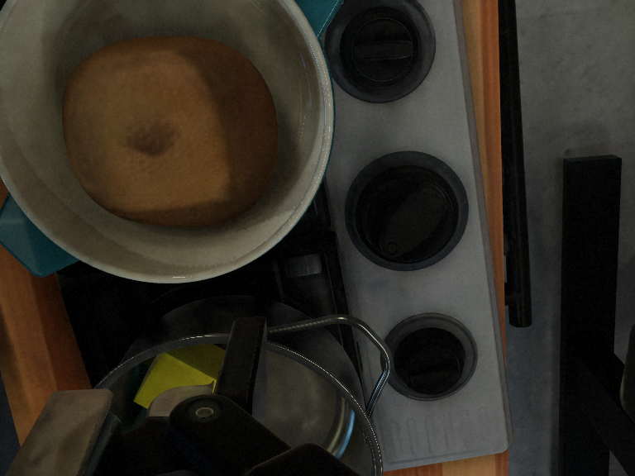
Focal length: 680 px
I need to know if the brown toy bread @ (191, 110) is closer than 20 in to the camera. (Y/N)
Y
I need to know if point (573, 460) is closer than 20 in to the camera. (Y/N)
N
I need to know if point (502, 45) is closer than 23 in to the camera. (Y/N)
Y
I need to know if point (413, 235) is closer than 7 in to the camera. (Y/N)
N
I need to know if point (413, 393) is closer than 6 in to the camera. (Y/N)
N
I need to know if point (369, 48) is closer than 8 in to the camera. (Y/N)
N
